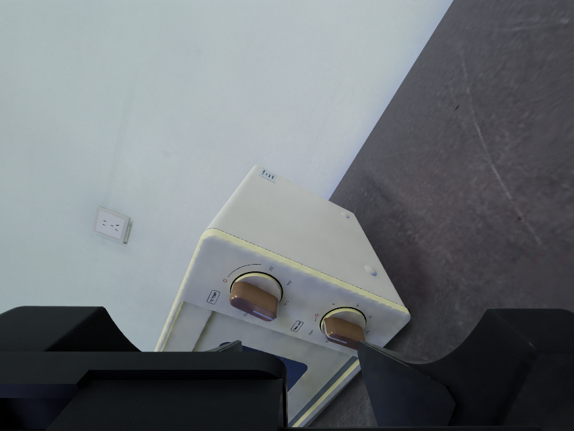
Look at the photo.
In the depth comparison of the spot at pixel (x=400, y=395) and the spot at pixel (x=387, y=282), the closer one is the spot at pixel (x=400, y=395).
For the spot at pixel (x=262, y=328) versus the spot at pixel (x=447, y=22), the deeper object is the spot at pixel (x=447, y=22).
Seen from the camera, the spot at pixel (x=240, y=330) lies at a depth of 19.3 cm.
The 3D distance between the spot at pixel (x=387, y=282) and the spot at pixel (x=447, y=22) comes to 52.2 cm.
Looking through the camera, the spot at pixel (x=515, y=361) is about 3.9 cm away.
